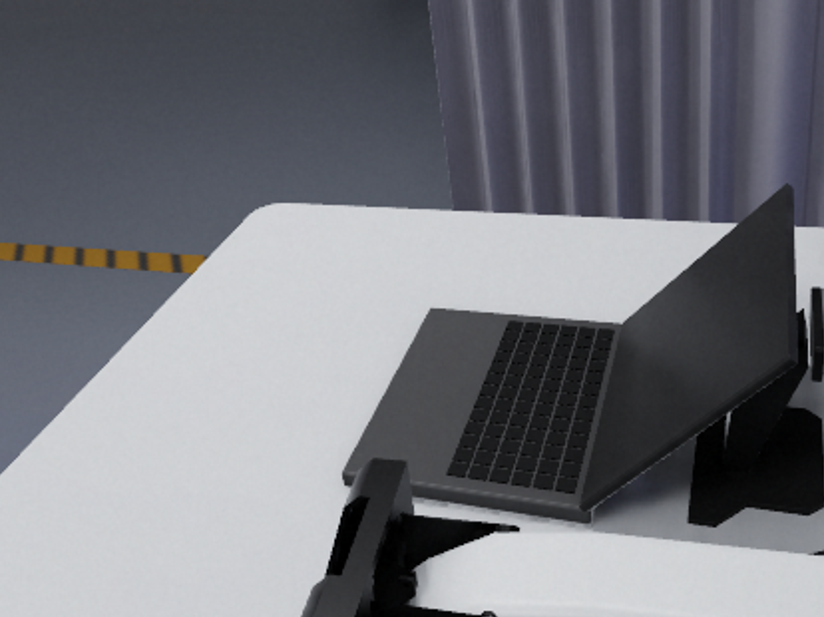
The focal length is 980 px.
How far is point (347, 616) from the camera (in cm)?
34.1
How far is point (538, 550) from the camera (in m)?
0.363
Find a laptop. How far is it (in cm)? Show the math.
Position in the image: (578, 438)
Edge pixels: (342, 475), (795, 315)
Size in pixels = sqrt((795 - 342)^2 + (475 - 315)^2) = 480 px
Real size ≈ 31.9 cm
Distance = focal length * real size / size in pixels = 980 * 31.9 / 480 = 65.1 cm
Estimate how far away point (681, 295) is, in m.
0.735
